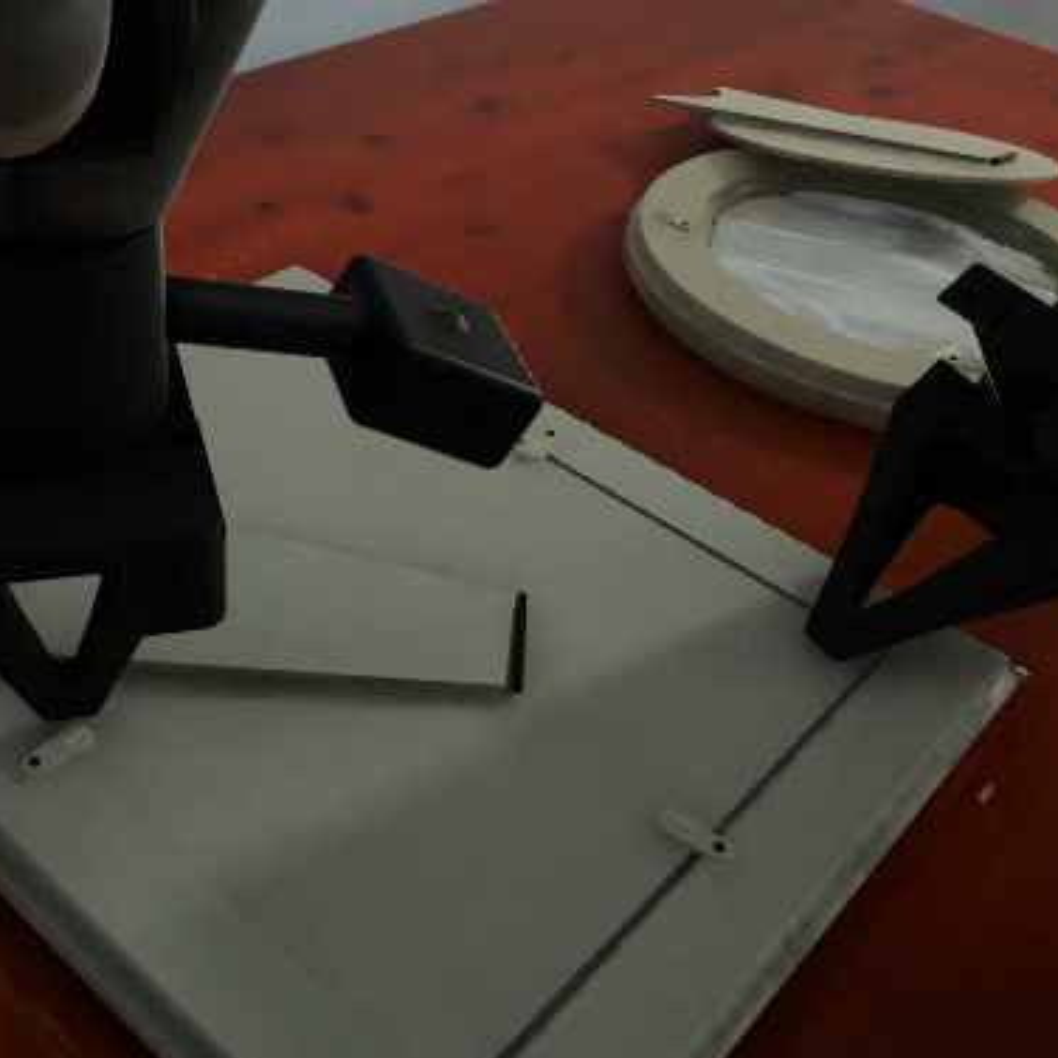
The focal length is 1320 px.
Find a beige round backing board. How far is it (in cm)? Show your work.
Location: (814, 136)
Edge pixels: (715, 115), (1054, 179)
Size in the image = sqrt((1054 - 715)^2 + (179 - 115)^2) = 345 px
Real size: about 17.3 cm
Distance from the camera = focal length * real size / size in the image = 1320 * 17.3 / 345 = 66.2 cm
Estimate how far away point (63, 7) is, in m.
0.140
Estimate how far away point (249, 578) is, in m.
0.388
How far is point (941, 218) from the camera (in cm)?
65.3
